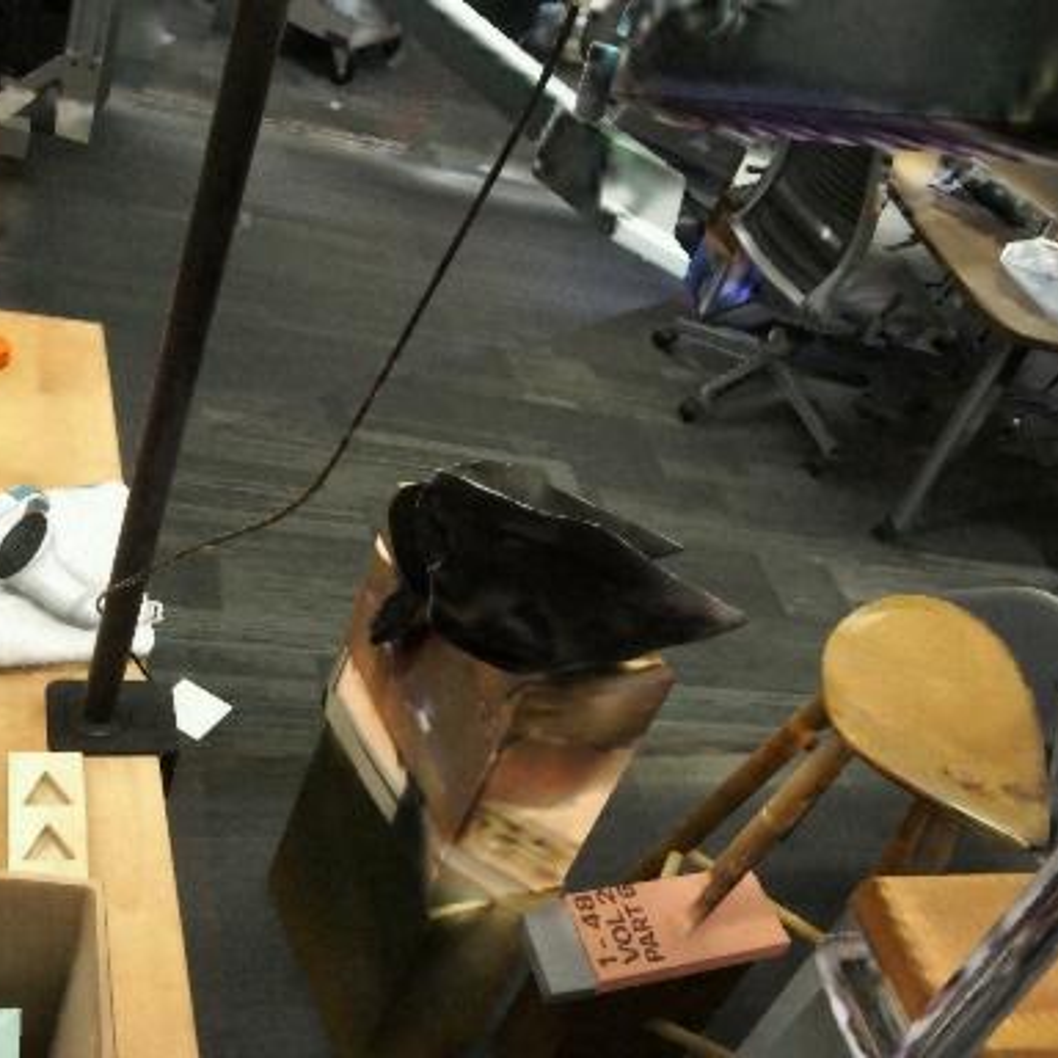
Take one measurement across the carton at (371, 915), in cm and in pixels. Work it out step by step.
True span ≈ 39.5 cm
Edges: (278, 851), (498, 1002)
Apparent span = sqrt((498 - 278)^2 + (1002 - 851)^2) = 267 px
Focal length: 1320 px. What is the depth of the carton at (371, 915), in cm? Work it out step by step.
Depth = focal length * true span / apparent span = 1320 * 39.5 / 267 = 195.3 cm
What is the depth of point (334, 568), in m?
2.629
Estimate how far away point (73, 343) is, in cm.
144.1
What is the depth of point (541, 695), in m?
1.404
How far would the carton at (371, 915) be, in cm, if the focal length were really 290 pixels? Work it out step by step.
Depth = focal length * true span / apparent span = 290 * 39.5 / 267 = 42.9 cm
